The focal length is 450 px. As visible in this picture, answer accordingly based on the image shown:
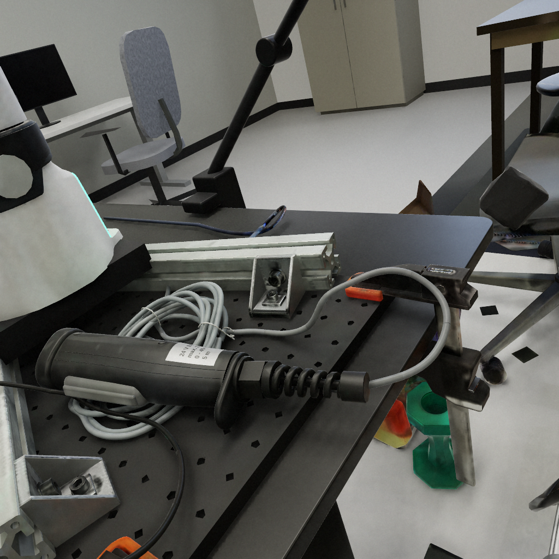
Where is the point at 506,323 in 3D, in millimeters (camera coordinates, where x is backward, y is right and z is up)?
(-1434, 718, -139)

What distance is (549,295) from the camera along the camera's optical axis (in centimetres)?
130.7

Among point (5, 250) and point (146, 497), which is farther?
point (5, 250)

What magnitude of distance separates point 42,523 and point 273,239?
0.286 m

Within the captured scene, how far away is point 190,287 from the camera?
0.419 m

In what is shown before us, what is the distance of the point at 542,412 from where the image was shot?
3.716 feet

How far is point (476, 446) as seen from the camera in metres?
1.100

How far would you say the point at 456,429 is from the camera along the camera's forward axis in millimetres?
414

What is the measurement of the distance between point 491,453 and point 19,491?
1.091m

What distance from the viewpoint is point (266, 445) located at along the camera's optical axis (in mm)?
280

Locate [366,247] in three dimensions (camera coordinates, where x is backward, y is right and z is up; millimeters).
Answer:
(-487, 94, 34)

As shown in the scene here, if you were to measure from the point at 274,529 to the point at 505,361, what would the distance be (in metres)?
1.248

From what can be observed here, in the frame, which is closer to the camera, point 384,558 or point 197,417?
point 197,417

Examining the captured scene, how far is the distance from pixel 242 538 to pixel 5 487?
0.438 ft

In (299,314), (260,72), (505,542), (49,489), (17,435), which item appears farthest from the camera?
(505,542)

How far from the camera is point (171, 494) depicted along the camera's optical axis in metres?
0.270

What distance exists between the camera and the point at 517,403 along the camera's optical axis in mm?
1175
